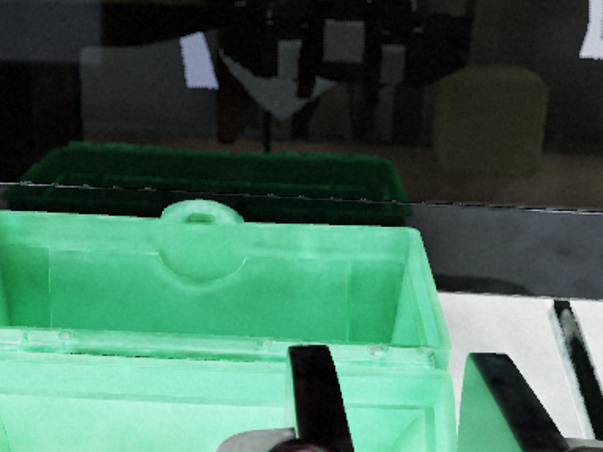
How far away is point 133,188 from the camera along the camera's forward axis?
308 mm

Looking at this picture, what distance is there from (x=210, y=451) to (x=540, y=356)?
161 millimetres

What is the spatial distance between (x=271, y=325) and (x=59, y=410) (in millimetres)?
93

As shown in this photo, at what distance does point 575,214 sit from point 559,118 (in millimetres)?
32

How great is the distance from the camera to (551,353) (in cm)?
36.2

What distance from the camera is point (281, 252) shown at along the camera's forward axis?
0.305 m

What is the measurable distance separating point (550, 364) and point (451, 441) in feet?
0.493

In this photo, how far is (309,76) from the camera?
29.6 cm

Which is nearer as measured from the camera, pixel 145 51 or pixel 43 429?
pixel 43 429

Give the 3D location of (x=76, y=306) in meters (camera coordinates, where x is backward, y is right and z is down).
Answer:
(-0.311, -0.074, 0.026)

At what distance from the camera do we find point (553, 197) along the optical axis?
30.9cm

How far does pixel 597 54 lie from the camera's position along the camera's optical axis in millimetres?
294

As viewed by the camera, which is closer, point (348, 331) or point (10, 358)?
point (10, 358)

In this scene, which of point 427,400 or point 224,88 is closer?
point 427,400

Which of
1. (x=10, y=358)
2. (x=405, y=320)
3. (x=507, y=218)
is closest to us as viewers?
(x=10, y=358)

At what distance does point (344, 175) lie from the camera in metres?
0.307

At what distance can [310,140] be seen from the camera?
303 mm

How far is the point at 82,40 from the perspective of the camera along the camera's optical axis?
0.292 metres

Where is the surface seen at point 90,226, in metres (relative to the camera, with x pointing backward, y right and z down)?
(-0.302, -0.067, 0.000)

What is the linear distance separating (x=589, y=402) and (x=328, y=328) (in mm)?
83

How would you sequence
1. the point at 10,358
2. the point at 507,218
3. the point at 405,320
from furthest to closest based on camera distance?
1. the point at 507,218
2. the point at 405,320
3. the point at 10,358

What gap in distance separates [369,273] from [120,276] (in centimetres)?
8.0

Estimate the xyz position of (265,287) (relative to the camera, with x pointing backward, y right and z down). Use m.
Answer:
(-0.307, -0.012, 0.020)
